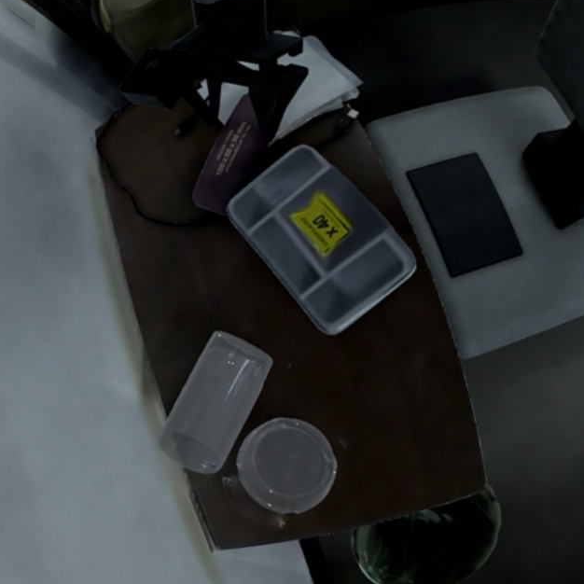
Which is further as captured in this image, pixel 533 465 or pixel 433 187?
pixel 533 465

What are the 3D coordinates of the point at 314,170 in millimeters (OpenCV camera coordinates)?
(20, -99, 282)

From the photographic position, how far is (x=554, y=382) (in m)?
0.667

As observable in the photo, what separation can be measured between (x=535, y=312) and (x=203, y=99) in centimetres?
59.7

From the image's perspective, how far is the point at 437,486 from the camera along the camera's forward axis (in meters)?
0.305

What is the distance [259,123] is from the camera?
30.0 centimetres

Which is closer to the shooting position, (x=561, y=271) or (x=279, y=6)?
(x=279, y=6)

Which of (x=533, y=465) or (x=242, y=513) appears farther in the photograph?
(x=533, y=465)

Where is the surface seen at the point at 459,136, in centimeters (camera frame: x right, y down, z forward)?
(31.2, -29.9, 59.1)

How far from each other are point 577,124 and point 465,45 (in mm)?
644

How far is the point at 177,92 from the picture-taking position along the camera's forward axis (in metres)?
0.213

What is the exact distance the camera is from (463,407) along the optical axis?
312 mm

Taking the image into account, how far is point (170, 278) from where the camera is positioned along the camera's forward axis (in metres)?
0.388

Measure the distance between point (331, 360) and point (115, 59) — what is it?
1.747 feet

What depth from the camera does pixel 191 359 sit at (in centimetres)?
37.1

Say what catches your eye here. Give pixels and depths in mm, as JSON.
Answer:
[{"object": "plastic box", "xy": [289, 231], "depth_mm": 280}, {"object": "clear round dish", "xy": [300, 475], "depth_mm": 326}, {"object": "clear cylindrical cup", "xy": [202, 448], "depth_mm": 290}]

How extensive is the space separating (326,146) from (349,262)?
0.171 meters

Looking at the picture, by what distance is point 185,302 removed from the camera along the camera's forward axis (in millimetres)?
381
